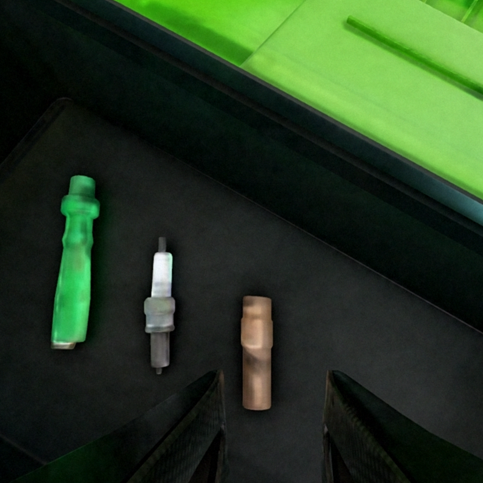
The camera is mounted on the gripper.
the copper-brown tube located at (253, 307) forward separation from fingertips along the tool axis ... 9 centimeters
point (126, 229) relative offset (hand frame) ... left: 9 centimeters / up: 2 centimeters / forward: 12 centimeters
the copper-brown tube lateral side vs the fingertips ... left
